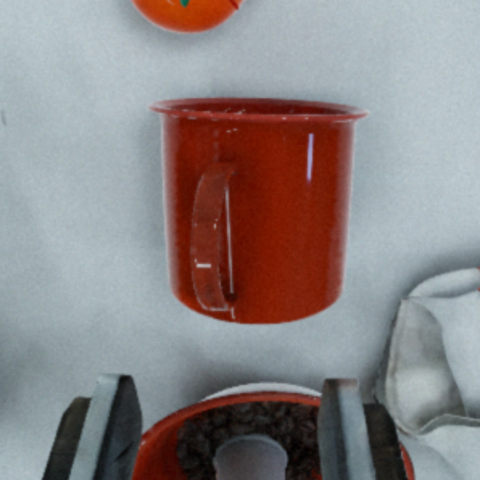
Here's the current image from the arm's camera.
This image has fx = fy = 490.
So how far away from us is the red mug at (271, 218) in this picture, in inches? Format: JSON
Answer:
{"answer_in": 6.8}
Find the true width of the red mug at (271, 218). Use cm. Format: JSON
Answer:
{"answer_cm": 7.4}
